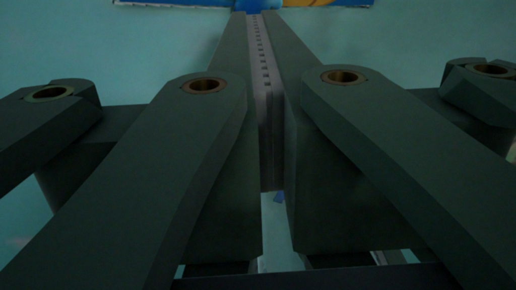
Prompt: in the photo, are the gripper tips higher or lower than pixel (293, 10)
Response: The gripper tips are lower in the photo.

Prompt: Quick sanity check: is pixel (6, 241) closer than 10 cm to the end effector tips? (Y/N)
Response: N.

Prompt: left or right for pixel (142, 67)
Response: Left, that's it.

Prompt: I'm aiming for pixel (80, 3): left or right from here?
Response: Hmm, left.

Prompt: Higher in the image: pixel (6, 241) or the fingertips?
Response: The fingertips are higher in the image.

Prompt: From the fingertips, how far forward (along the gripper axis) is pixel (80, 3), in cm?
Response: About 2.7 cm.

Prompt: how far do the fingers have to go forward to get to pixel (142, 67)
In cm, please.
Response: 2.7 cm more.

